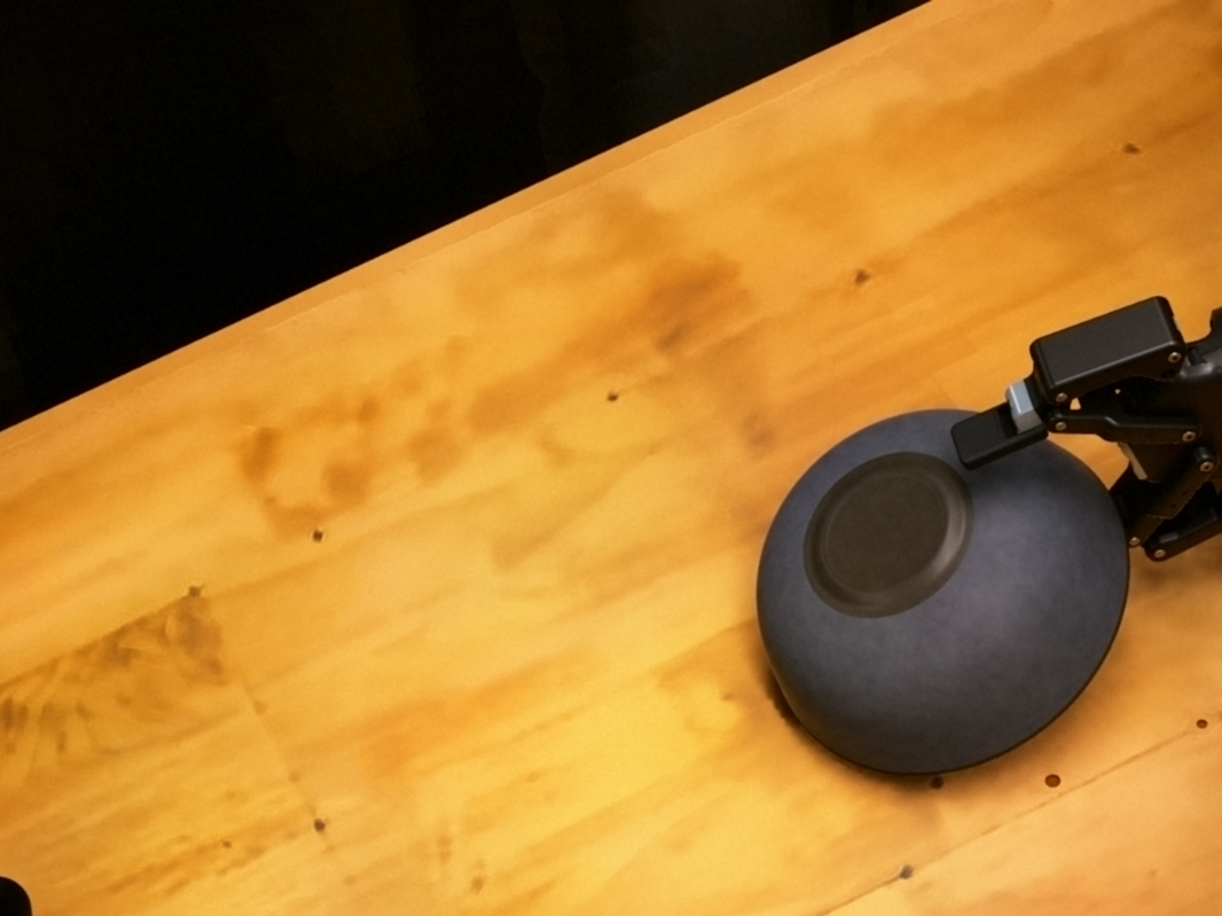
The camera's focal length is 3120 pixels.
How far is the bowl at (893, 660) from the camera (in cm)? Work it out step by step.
Real size ≈ 15.7 cm
Edge pixels: (769, 527), (1102, 663)
Apparent size = sqrt((1102 - 769)^2 + (663 - 527)^2) = 360 px
Distance = focal length * real size / apparent size = 3120 * 15.7 / 360 = 136.1 cm
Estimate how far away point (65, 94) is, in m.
1.525
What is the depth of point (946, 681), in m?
1.304
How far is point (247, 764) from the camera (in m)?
1.429
